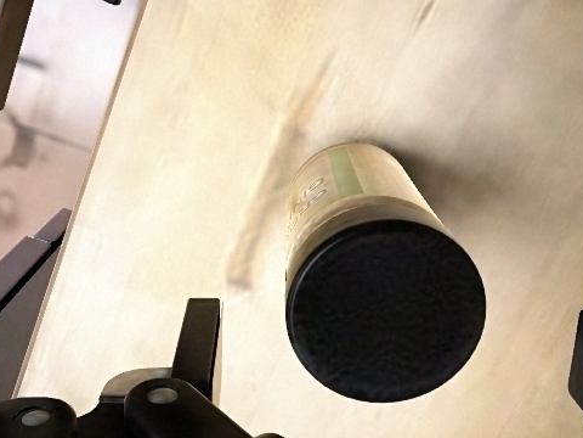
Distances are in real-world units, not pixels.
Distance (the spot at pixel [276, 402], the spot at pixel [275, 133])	0.112 m
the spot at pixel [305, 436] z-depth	0.303 m
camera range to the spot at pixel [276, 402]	0.298 m
